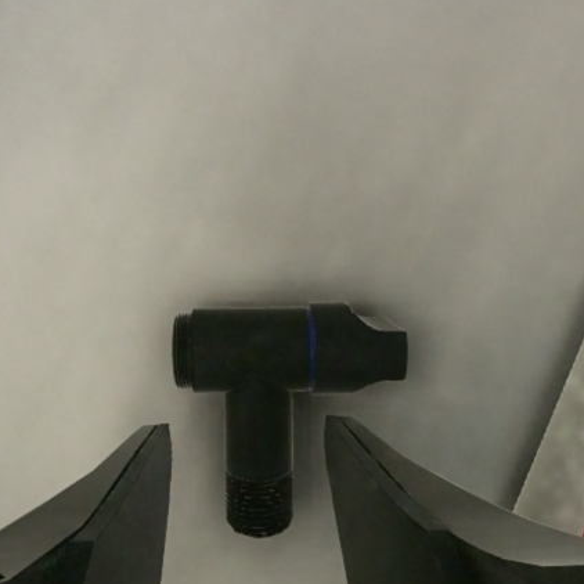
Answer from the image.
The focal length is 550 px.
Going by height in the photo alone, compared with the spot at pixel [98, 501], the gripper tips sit higher.
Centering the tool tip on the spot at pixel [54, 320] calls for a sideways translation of 6 centimeters left.
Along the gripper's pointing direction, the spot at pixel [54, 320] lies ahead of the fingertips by 4 centimeters.
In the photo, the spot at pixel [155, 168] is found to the left of the gripper.
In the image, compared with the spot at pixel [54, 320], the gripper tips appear lower.
